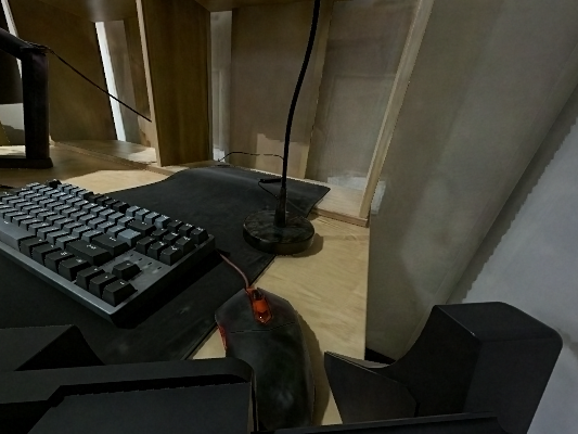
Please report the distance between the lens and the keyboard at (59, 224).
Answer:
9.4 inches.
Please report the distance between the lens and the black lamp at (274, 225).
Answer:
13.2 inches.
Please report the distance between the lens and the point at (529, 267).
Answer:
18.4 inches.
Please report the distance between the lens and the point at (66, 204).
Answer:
11.0 inches.
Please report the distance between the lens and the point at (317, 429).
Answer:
1.3 inches.
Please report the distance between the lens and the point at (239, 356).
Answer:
5.3 inches.
